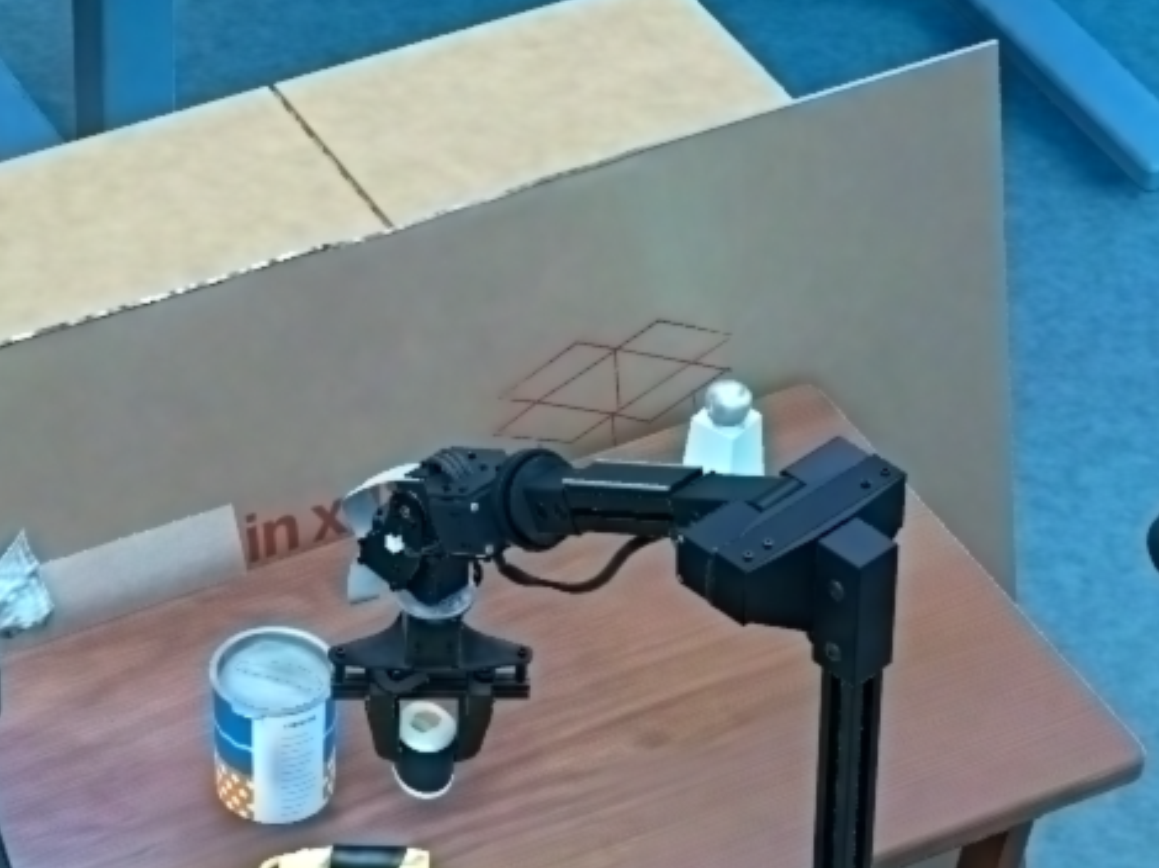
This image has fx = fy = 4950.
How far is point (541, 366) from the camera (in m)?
2.74
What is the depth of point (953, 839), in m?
2.56
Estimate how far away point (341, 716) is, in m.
2.61
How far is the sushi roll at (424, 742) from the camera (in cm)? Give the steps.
Real span ≈ 4.8 cm
Opposite edges: (421, 796), (427, 702)
Span in pixels = sqrt((427 - 421)^2 + (796 - 702)^2) = 94 px
Depth = focal length * real span / span in pixels = 4950 * 4.8 / 94 = 252.8 cm
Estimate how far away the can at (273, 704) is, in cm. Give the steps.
Real span ≈ 10.1 cm
Opposite edges: (269, 626), (281, 823)
Span in pixels = sqrt((281 - 269)^2 + (823 - 626)^2) = 197 px
Depth = focal length * real span / span in pixels = 4950 * 10.1 / 197 = 253.8 cm
